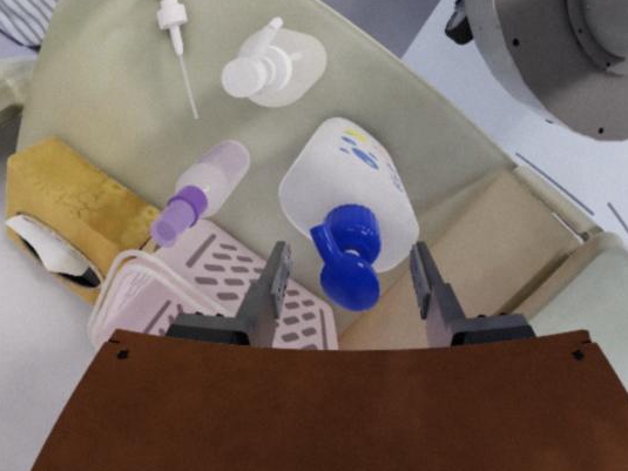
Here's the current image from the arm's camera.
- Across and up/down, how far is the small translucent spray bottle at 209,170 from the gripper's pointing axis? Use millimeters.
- 102 mm to the left, then 17 mm up
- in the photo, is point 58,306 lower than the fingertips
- Yes
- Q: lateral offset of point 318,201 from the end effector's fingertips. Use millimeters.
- 17 mm to the left
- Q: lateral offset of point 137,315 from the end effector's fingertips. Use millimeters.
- 236 mm to the left
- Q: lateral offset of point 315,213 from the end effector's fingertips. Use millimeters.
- 19 mm to the left
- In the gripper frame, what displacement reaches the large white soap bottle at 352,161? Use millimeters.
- 1 mm to the right, then 35 mm up, then 42 mm forward
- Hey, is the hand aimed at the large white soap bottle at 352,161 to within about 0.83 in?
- No
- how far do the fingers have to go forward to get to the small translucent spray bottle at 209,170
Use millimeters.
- About 80 mm
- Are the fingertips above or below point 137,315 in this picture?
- Above
